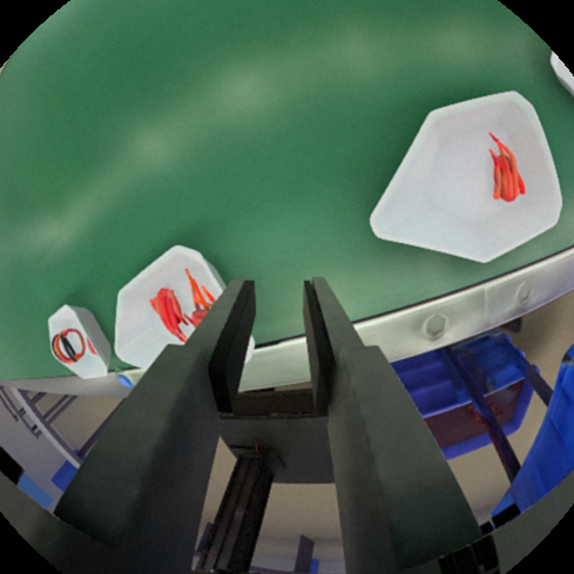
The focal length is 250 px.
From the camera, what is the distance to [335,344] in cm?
4.5

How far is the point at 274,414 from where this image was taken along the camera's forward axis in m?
0.73

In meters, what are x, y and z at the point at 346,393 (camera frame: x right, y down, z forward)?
(0.008, 0.015, 0.032)

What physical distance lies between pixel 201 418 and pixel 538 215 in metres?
0.19

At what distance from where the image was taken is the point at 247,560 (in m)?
0.43

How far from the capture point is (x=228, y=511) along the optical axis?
0.57 m

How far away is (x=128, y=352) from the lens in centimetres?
17.9

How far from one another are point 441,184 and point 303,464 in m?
1.01

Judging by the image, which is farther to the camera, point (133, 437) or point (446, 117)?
point (446, 117)

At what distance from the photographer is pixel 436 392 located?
2.395 feet

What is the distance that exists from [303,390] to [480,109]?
0.86 meters

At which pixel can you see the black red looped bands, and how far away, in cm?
(73,360), 19.6 cm

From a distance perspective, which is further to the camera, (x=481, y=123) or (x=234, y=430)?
(x=234, y=430)

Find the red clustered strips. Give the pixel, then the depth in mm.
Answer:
(171, 315), 163 mm

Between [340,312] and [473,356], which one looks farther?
[473,356]

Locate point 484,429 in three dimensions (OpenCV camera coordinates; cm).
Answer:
(88.3, 62.8, 72.8)

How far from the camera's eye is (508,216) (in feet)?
0.35

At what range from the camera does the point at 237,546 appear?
422 millimetres

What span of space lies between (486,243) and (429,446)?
0.14 m

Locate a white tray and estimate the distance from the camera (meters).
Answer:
[437,188], 0.117 meters
